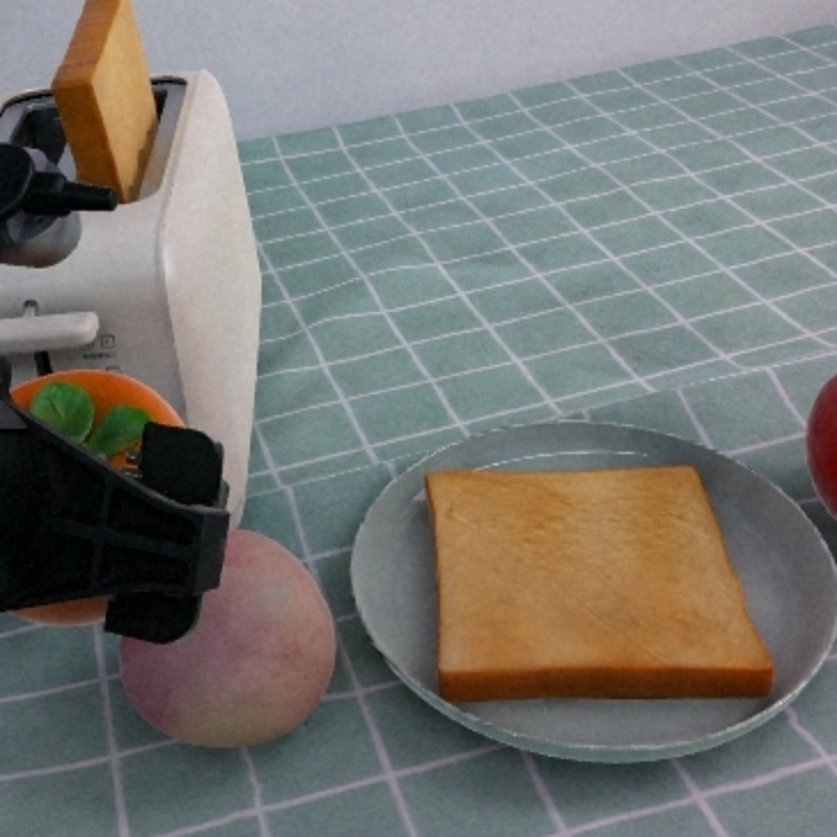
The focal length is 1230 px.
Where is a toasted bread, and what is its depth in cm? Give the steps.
Position in the image: (544, 611)
Opposite edges: (438, 588), (737, 582)
Size in the image = sqrt((737 - 438)^2 + (588 - 582)^2) = 299 px
True size: about 11.1 cm
Depth = focal length * true size / size in the image = 1230 * 11.1 / 299 = 45.7 cm
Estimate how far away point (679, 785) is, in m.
0.413
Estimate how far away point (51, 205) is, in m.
0.289
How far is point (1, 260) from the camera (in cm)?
30.9
